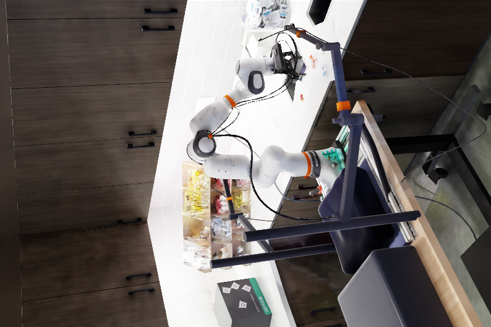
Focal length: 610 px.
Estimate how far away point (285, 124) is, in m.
3.306
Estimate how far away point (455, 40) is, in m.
2.853
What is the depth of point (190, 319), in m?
3.895
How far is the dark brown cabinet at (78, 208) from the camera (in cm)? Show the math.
True span ~ 78.7 cm
Edges: (18, 214), (150, 202)
Apparent span = sqrt((150 - 18)**2 + (214 - 202)**2) = 133 px
Distance = focal length * true span / apparent span = 610 * 78.7 / 133 = 361.0 cm
